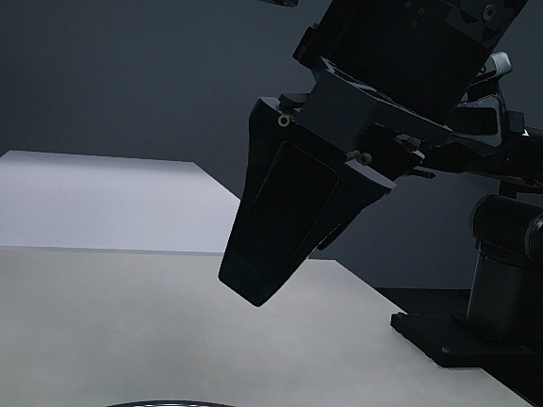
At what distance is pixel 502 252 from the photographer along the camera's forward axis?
0.714 m

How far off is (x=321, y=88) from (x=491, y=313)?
58.9 centimetres

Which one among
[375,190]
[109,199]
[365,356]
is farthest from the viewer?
[109,199]

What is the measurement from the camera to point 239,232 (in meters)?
0.240

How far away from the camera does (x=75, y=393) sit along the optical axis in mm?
533

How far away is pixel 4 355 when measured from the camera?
589mm

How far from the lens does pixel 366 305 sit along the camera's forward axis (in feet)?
2.818

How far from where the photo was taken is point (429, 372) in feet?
2.161

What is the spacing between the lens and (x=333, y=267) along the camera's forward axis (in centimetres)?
104.6

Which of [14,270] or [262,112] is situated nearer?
[262,112]

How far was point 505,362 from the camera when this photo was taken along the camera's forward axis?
688 millimetres

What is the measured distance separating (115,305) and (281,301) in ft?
0.710

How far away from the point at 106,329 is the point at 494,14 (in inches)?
21.71

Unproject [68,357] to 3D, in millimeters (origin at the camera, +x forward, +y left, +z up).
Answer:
(600, 195, -148)

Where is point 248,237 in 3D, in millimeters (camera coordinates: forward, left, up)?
(240, 9, -13)

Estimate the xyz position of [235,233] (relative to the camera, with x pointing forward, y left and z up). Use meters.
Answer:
(0.240, 0.014, -0.011)

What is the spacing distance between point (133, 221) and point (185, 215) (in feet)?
0.483

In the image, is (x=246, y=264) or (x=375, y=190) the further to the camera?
(x=246, y=264)

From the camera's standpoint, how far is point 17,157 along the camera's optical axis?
202.8cm

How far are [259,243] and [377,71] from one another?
0.081 meters

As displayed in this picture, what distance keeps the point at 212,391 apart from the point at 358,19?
40.1 centimetres

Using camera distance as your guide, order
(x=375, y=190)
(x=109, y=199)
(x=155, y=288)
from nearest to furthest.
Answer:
(x=375, y=190) < (x=155, y=288) < (x=109, y=199)
